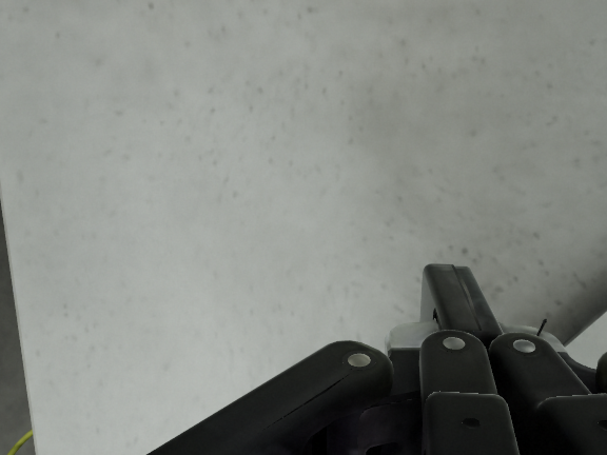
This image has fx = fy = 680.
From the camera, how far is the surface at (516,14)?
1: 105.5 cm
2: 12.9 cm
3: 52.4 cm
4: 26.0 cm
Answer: 4
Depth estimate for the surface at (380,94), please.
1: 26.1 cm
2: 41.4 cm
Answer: 1
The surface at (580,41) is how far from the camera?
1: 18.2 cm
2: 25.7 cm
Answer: 2
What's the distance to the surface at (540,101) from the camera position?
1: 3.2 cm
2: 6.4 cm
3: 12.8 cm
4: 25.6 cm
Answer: 4
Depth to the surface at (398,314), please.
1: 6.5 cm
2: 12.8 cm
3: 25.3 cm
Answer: 3
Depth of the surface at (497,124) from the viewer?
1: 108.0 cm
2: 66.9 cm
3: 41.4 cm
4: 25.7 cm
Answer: 4
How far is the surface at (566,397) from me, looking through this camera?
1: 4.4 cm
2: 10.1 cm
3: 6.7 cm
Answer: 2
